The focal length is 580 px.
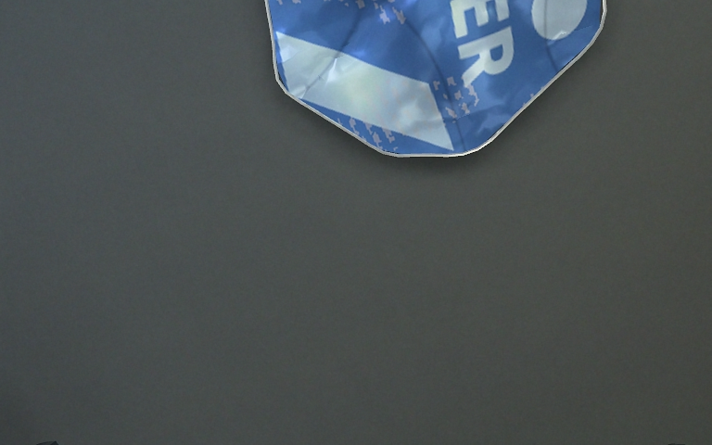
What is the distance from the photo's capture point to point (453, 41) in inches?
7.30

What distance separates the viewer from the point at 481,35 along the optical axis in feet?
0.60

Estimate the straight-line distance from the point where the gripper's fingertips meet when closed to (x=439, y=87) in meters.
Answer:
0.13

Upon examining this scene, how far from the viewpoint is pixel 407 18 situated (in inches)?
7.21

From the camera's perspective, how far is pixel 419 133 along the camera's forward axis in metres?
0.20

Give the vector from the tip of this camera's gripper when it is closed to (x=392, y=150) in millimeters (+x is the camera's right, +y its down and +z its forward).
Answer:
(13, -67, 108)

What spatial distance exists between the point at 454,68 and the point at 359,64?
0.03 meters

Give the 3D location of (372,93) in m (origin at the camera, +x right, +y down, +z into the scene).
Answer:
(0.005, -0.044, 0.194)

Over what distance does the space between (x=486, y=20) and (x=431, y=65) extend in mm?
22

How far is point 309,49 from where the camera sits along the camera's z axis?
0.638ft

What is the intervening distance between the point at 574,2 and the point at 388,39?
0.06 metres

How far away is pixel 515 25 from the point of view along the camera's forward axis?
186 mm

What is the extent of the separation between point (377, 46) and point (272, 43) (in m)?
0.04

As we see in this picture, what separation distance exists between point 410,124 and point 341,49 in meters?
0.03

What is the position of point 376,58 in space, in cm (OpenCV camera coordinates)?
(0.7, -5.4, 19.1)

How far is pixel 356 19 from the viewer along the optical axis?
0.19 metres

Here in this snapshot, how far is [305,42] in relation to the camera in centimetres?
19.4

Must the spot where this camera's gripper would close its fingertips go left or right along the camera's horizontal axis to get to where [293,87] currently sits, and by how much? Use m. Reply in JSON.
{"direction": "left", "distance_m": 0.022}

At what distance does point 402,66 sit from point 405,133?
0.90 inches

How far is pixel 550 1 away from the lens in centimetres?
18.5

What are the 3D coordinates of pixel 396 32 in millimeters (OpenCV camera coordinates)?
(13, -61, 186)
